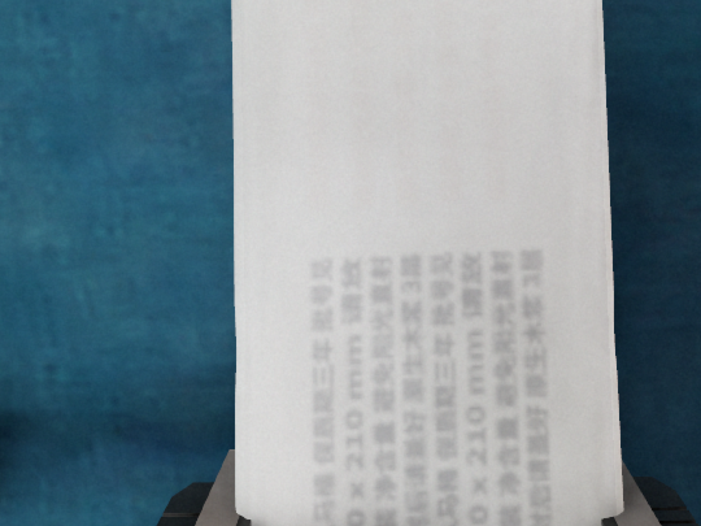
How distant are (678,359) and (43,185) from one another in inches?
5.53

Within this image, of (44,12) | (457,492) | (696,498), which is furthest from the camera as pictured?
(44,12)

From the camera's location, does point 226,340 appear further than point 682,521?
Yes

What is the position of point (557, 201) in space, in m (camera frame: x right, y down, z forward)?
(0.026, -0.008, 0.130)

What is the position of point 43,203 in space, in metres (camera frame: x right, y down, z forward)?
(-0.066, -0.013, 0.230)

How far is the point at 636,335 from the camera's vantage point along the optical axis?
0.722 ft

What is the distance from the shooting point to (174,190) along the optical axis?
0.229 metres

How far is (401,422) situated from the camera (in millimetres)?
128

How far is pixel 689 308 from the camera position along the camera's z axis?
220 mm

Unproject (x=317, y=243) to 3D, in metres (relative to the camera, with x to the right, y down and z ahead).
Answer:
(-0.004, -0.002, 0.131)

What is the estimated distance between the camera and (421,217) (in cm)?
13.1

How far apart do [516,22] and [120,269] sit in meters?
0.122

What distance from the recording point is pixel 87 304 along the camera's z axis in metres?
0.227

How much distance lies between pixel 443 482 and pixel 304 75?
53mm

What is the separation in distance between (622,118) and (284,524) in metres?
0.135

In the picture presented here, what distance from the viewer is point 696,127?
8.89 inches

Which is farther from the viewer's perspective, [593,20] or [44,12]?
[44,12]

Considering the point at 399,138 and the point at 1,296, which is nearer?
the point at 399,138

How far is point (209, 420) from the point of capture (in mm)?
222

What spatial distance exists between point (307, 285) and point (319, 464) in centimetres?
2.2

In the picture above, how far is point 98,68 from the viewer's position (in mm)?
234

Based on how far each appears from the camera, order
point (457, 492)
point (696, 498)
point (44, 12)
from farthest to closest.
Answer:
point (44, 12), point (696, 498), point (457, 492)

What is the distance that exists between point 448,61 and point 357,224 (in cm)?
2.4
